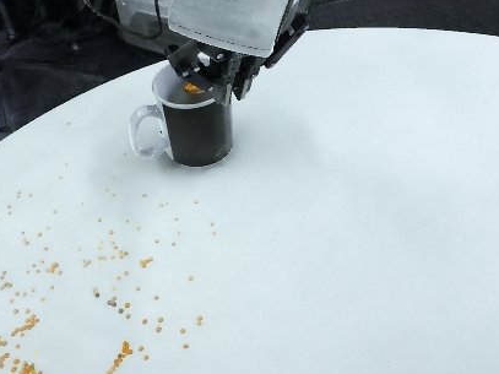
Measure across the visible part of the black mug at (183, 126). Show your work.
True span ≈ 11.6 cm
Edges: (145, 105), (229, 152)
Apparent span = √((229 − 145)² + (152 − 105)²) = 96 px
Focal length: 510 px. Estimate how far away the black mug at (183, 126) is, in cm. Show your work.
Distance from the camera = focal length × true span ÷ apparent span = 510 × 11.6 ÷ 96 = 61.6 cm
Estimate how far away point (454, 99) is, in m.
0.644
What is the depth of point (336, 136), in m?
0.619
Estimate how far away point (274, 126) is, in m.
0.644
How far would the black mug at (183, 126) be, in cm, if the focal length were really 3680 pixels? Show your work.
Distance from the camera = focal length × true span ÷ apparent span = 3680 × 11.6 ÷ 96 = 444.7 cm
